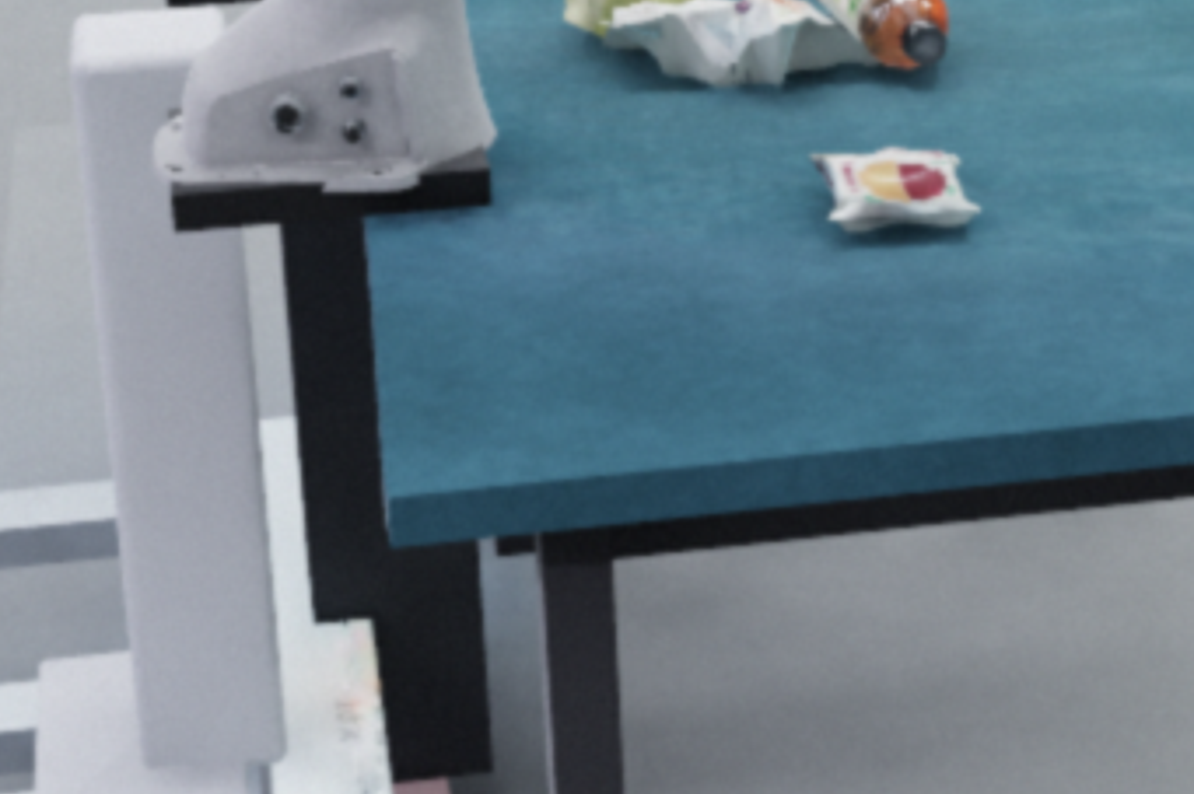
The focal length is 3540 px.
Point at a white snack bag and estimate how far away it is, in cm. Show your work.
Location: (709, 33)
Edges: (735, 0), (743, 83)
Span in pixels = sqrt((743 - 735)^2 + (83 - 0)^2) = 83 px
Real span: about 6.0 cm
Distance from the camera = focal length * real span / span in pixels = 3540 * 6.0 / 83 = 255.9 cm
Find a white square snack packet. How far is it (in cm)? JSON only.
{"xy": [859, 176], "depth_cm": 226.3}
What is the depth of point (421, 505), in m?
1.90
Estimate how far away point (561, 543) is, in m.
1.98
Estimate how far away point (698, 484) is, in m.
1.93
